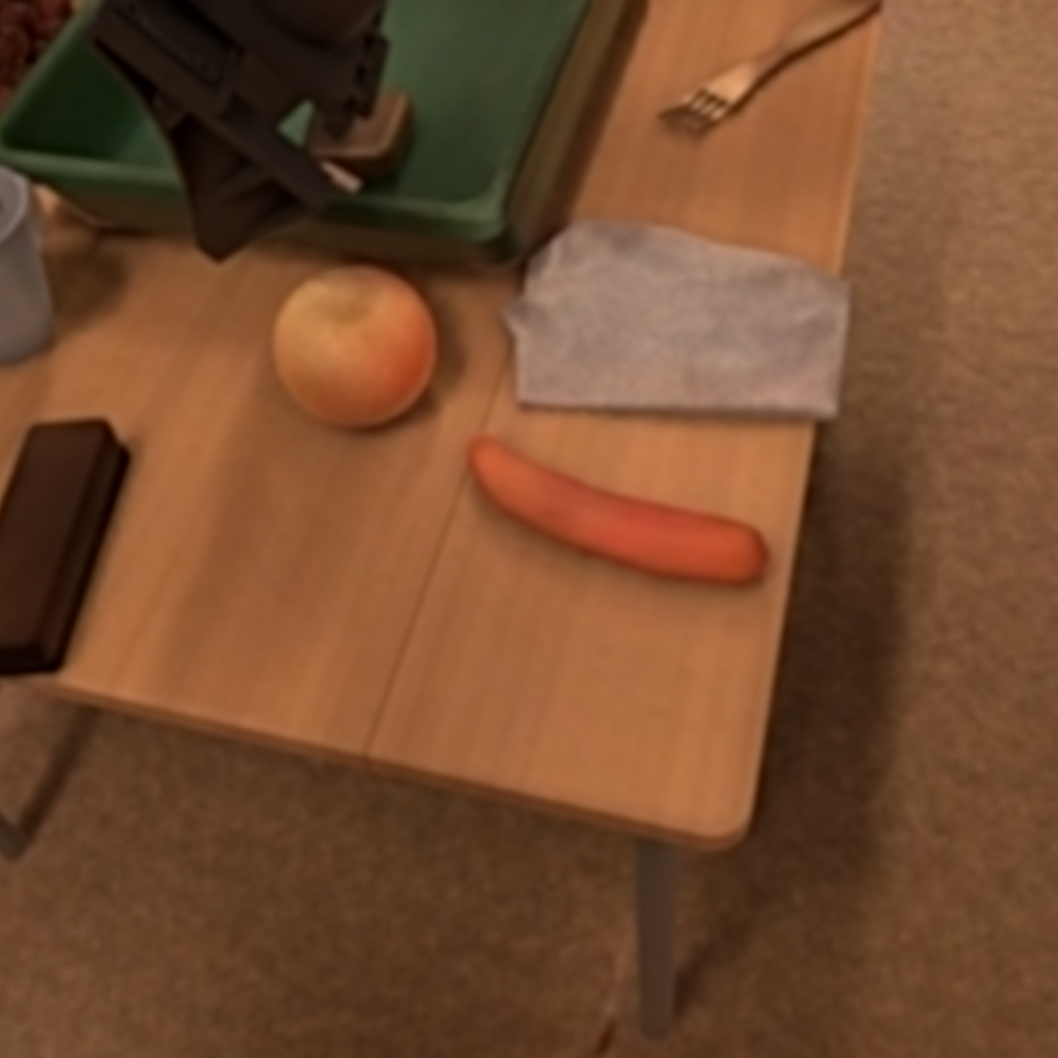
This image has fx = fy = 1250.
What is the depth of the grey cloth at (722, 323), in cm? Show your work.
True span ≈ 15.6 cm
Endpoints: (502, 310), (845, 331)
Span in pixels = √((845 - 502)² + (331 - 310)²) = 344 px
Distance = focal length · true span / span in pixels = 1250 · 15.6 / 344 = 56.7 cm
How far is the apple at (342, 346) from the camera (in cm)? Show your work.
True span ≈ 6.8 cm
Endpoints: (274, 346), (434, 346)
Span in pixels = 434 - 274 = 160 px
Distance = focal length · true span / span in pixels = 1250 · 6.8 / 160 = 53.1 cm
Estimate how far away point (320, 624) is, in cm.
50.2
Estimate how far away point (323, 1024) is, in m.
0.858
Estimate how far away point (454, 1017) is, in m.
0.852
